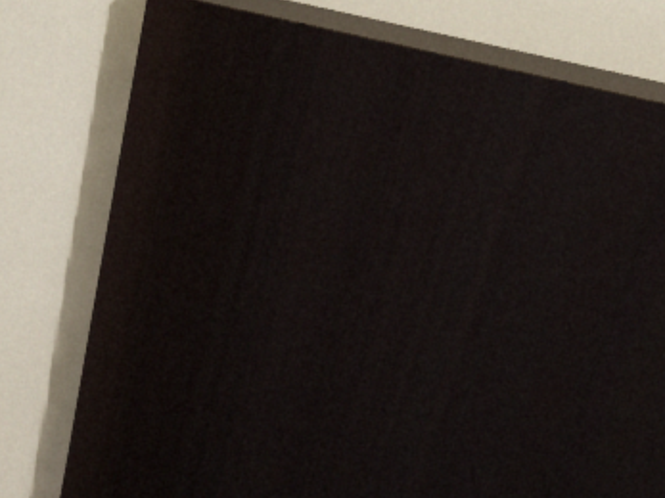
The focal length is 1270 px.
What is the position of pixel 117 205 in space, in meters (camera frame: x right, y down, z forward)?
(-0.238, -0.048, 1.404)

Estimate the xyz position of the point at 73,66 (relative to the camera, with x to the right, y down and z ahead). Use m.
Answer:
(-0.297, -0.210, 1.457)

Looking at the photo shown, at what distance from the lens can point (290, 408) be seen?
1.50 meters

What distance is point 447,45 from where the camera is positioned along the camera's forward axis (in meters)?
1.40

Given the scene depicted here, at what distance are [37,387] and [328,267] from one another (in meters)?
0.44

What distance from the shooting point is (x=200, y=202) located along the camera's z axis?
1.40 metres

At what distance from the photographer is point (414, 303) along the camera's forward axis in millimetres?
1451

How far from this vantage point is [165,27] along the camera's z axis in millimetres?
1332

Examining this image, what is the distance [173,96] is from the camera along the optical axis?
136.4cm

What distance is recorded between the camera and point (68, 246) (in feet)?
5.05

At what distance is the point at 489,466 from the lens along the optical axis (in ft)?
5.02

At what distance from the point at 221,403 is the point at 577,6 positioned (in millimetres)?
603

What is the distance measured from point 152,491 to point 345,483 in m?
0.24

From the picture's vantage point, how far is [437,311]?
1455mm

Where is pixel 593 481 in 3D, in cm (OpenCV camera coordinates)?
(31.1, 27.9, 153.9)
